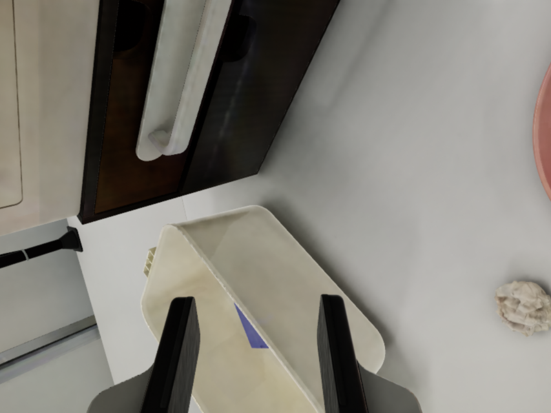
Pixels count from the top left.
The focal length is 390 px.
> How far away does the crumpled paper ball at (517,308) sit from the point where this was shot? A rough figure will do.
28 cm, roughly.
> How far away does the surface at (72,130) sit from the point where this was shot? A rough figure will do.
25 cm, roughly.
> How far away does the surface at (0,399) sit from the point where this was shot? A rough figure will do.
94 cm, roughly.
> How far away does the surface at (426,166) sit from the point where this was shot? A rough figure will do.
33 cm, roughly.
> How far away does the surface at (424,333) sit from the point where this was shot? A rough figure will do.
37 cm, roughly.
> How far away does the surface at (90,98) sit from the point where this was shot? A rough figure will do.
25 cm, roughly.
